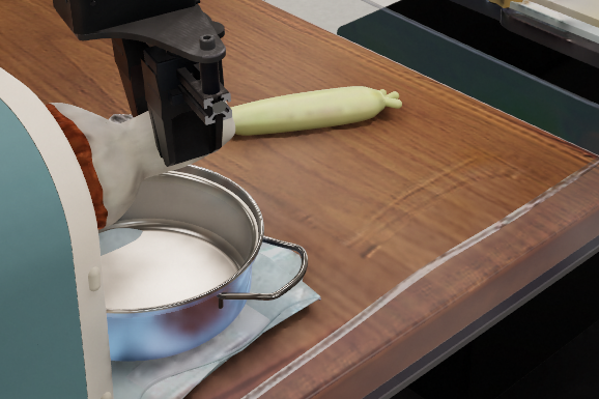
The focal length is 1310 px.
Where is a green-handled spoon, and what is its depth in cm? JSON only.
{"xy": [260, 116], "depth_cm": 64.2}
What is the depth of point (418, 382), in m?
1.196
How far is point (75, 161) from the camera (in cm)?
37.1
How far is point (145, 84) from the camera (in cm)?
48.3
